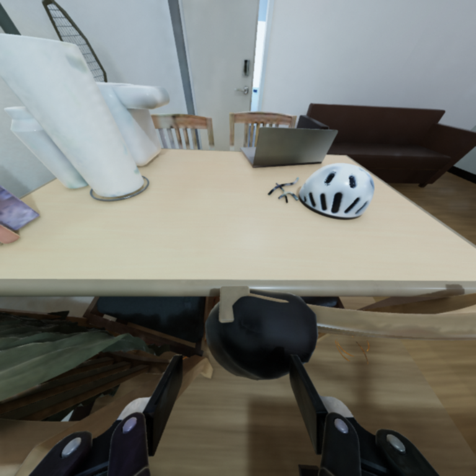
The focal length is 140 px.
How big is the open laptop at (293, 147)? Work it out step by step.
Actual size ≈ 38.2 cm
Edge pixels: (249, 147), (330, 147)
Size in the image = 330 - 249 = 81 px
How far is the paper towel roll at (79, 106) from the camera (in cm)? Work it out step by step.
Actual size ≈ 14.6 cm
Edge pixels: (45, 132), (100, 91)
Size in the image = √((100 - 45)² + (132 - 91)²) = 69 px
Depth = focal length × actual size / size in the image = 140 × 14.6 / 69 = 29.6 cm
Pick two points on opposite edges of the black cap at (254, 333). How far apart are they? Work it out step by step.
Actual size ≈ 12.9 cm
Edge pixels: (205, 328), (316, 341)
Size in the image = √((316 - 205)² + (341 - 328)²) = 112 px
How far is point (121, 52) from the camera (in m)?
0.831
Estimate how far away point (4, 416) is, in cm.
13.7
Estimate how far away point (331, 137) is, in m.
0.585
